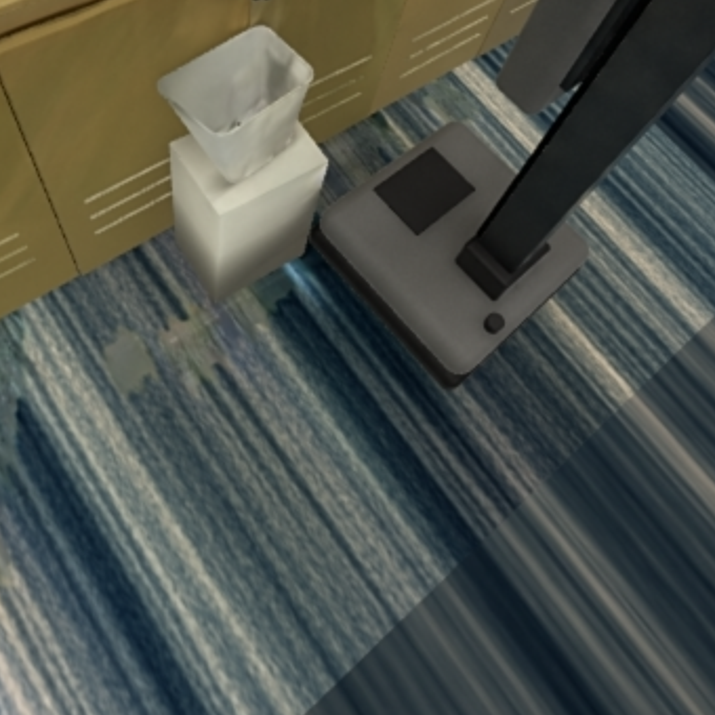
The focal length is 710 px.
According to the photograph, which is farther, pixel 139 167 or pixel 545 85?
pixel 139 167

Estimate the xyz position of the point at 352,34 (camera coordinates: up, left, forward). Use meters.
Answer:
(0.696, 0.013, 1.408)

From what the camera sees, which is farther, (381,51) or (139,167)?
(381,51)

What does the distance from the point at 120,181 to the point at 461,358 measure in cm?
77.0

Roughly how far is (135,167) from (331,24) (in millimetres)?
481

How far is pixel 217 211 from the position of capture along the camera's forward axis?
1265 mm

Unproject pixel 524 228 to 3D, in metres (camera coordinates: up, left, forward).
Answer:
(0.256, -0.318, 1.326)

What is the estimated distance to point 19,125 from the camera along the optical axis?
1.047 m

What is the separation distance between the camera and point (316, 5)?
4.044 ft

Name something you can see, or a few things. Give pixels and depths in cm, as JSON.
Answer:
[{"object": "white block", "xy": [223, 255], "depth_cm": 143.3}, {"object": "white bin", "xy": [230, 76], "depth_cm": 121.2}]

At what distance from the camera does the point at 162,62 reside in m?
1.102

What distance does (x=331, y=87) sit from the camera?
155.5 centimetres

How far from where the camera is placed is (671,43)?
2.754ft

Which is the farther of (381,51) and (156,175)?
(381,51)

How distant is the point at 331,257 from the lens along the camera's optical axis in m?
1.615

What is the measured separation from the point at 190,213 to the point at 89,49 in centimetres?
47.6

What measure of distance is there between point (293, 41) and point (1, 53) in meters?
0.578

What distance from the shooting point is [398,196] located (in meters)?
1.566
